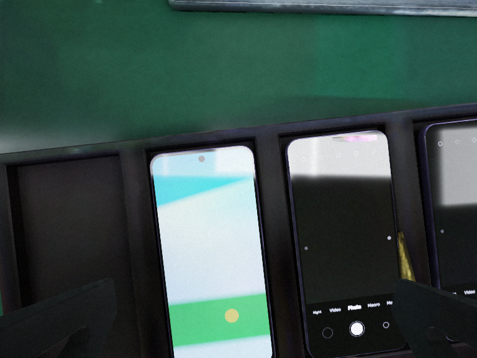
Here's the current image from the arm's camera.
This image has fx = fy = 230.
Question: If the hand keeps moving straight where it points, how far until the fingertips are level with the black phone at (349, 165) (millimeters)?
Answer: ~94 mm.

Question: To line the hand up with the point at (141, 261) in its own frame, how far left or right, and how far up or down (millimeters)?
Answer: Left: 75 mm / down: 35 mm.

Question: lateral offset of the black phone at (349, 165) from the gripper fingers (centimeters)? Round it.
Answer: Right: 8 cm.

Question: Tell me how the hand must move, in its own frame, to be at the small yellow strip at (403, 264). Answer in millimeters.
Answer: Right: 116 mm / down: 39 mm / forward: 81 mm.

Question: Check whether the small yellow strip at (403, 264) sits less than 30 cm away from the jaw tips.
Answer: Yes.

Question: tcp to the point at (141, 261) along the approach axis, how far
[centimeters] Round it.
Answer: ~8 cm.

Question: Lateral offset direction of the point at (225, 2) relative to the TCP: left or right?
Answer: Left.

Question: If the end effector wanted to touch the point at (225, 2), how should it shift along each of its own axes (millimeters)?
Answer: Left: 16 mm / up: 155 mm / forward: 133 mm.

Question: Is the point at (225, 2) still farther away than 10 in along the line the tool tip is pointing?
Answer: No.

